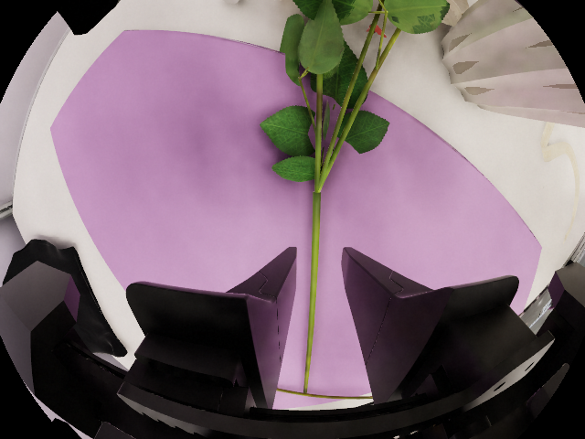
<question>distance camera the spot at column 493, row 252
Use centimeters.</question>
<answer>Close to 15.6 centimeters.</answer>
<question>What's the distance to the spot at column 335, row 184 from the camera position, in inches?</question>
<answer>5.5 inches, roughly.</answer>
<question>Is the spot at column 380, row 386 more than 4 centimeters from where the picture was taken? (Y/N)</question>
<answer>Y</answer>
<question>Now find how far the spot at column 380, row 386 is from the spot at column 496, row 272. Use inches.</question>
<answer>Roughly 9.2 inches in a straight line.</answer>
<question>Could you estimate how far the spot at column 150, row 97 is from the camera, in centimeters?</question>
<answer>11.9 centimeters or so.</answer>
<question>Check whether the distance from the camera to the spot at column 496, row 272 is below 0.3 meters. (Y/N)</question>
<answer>Y</answer>
